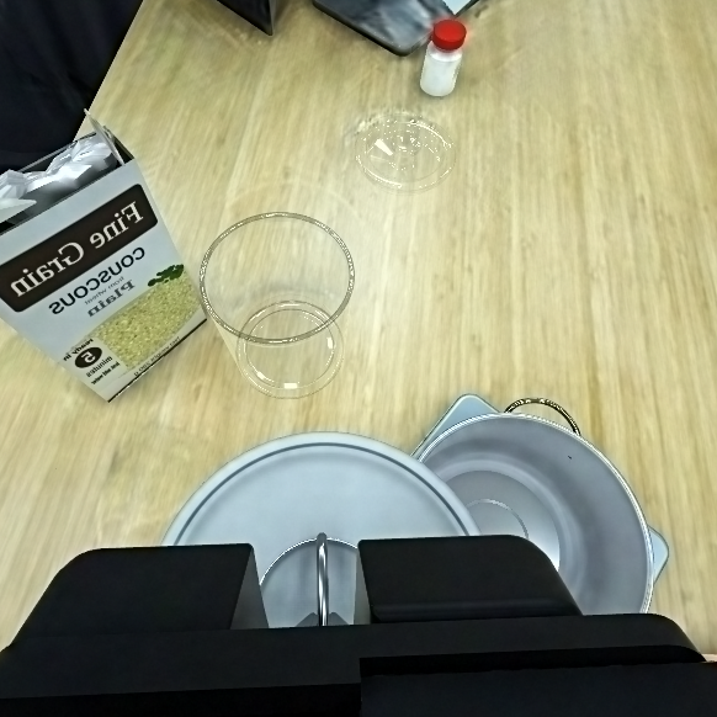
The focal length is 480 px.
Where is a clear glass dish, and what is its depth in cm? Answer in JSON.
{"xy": [391, 159], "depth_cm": 43.1}
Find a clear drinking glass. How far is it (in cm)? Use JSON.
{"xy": [253, 295], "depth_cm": 35.0}
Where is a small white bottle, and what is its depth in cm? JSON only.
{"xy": [439, 70], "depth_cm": 44.8}
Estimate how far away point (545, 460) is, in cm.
28.8
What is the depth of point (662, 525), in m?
0.314
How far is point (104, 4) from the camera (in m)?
1.005
